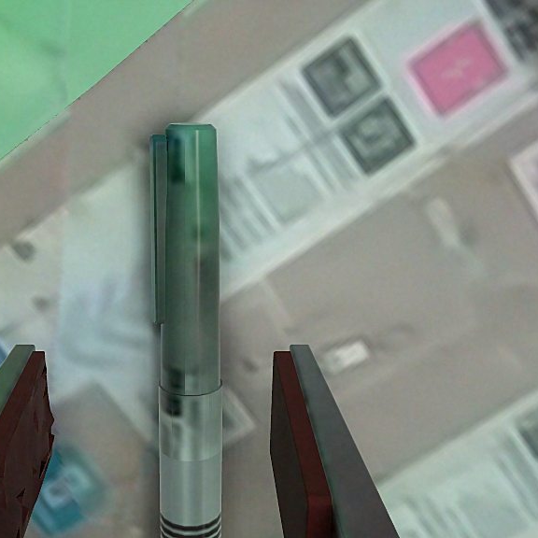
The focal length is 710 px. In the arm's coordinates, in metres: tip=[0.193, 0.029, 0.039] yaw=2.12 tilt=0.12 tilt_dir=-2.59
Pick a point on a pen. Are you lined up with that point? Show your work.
Pen: pixel (191, 478)
Where the gripper would land: (168, 360)
Gap right in the picture ~ 0.006 m
Gap up in the picture ~ -0.027 m
Picture right, in the arm's axes = (cos(yaw), sin(yaw)) = (cos(2.12), sin(2.12)) = (-0.522, 0.853)
Picture up, in the arm's axes = (-sin(yaw), cos(yaw)) = (-0.853, -0.522)
Move = gap right * picture right + gap up * picture up = 0.006 * (-0.522, 0.853) + (-0.027) * (-0.853, -0.522) = (0.020, 0.019) m
New position = tip + move = (0.193, 0.029) + (0.020, 0.019) = (0.213, 0.048) m
Distance to move = sqrt(0.020**2 + 0.019**2) = 0.028 m
Lined up (within 0.02 m)? 0.028 >= 0.02, so no
